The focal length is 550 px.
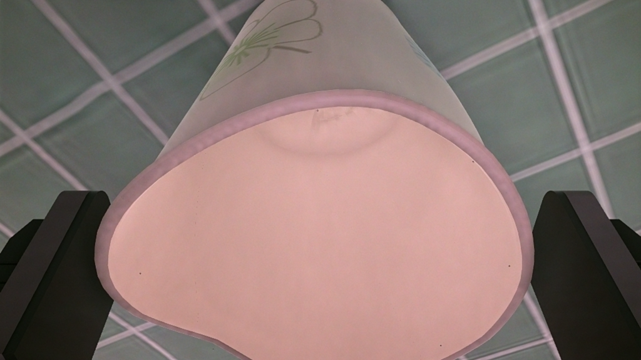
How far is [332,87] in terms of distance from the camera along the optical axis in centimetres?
8.5

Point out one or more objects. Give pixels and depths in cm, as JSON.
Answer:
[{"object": "white paper cup", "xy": [357, 240], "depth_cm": 14.4}]

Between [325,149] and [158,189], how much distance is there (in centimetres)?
6.9

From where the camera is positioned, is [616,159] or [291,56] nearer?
[291,56]

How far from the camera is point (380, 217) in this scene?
144 mm

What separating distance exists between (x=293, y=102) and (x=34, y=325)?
48mm

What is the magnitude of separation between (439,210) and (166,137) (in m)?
0.092

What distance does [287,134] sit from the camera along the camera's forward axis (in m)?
0.167

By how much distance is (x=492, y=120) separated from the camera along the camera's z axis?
0.565 ft

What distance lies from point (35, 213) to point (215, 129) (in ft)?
0.476

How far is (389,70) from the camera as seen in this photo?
0.100m

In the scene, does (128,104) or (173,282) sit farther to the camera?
(128,104)

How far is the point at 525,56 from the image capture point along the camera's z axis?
6.26 inches

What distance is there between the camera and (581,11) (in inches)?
5.93

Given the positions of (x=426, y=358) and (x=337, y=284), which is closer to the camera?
(x=426, y=358)

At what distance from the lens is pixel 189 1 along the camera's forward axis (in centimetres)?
14.9

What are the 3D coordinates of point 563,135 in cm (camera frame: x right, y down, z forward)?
(7.7, -1.4, 17.6)

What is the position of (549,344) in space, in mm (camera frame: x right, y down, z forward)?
(102, 74, 245)
